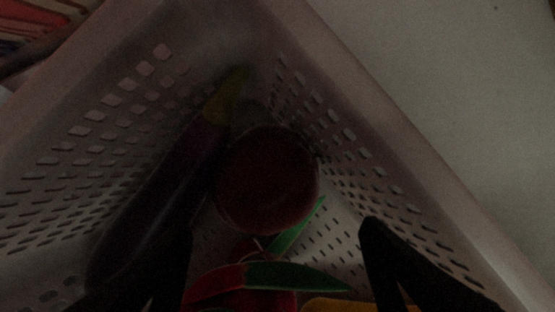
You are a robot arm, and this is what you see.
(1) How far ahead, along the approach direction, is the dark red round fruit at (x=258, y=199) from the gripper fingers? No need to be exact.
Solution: Looking down the gripper's axis, the fingertips are behind the dark red round fruit at (x=258, y=199) by 0.02m.
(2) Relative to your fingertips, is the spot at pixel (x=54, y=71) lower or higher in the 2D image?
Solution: In the 2D image, the spot at pixel (x=54, y=71) appears higher than the fingertips.
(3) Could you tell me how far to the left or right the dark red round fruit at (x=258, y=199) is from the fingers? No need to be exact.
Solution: For the fingers to line up with the dark red round fruit at (x=258, y=199), the hand should shift 0.01m left.
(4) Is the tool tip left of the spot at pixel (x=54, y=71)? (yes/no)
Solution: No.
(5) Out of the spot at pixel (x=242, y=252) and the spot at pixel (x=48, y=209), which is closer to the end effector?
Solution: Of the spot at pixel (x=242, y=252) and the spot at pixel (x=48, y=209), the one closer to the gripper's fingertips is the spot at pixel (x=242, y=252).
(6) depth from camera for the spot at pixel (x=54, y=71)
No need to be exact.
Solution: The range from the camera to the spot at pixel (x=54, y=71) is 0.08m.
